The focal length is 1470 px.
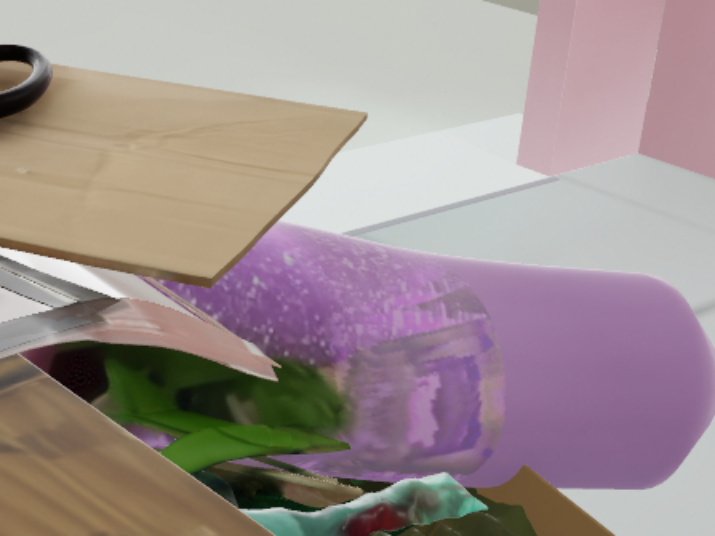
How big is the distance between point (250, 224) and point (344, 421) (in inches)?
13.55

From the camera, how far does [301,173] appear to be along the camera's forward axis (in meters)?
0.427

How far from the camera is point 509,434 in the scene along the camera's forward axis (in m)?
0.760

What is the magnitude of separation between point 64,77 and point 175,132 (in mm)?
67

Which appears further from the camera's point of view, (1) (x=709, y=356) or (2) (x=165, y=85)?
(1) (x=709, y=356)

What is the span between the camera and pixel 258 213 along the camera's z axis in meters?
0.392

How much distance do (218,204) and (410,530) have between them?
37.5 cm

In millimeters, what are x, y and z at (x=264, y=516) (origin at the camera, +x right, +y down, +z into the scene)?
(-32, 85, 501)

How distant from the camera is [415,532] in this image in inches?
28.79

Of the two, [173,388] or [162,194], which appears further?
[173,388]

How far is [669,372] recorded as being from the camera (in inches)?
31.18

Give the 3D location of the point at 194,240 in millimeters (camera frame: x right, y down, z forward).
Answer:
(-41, -7, 370)

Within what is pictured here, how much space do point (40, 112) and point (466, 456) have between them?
370mm

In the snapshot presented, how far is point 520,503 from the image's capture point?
0.784 m

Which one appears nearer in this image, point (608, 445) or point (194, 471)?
point (194, 471)

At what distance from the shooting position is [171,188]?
1.327 ft

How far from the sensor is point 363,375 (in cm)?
71.1

